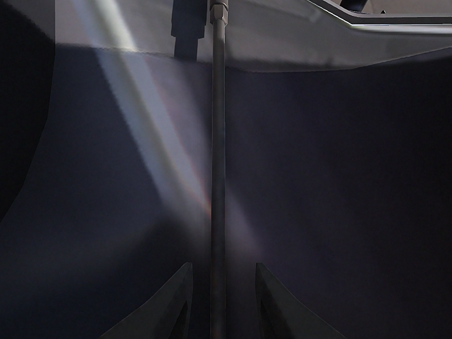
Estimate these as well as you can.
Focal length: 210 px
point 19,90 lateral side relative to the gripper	left
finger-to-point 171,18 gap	16.6 cm
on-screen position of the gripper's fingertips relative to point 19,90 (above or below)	below
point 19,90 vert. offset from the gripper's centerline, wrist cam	up 8.2 cm
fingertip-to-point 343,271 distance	8.8 cm
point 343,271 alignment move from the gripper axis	right 7.7 cm, down 2.8 cm
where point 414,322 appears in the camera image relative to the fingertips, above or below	below
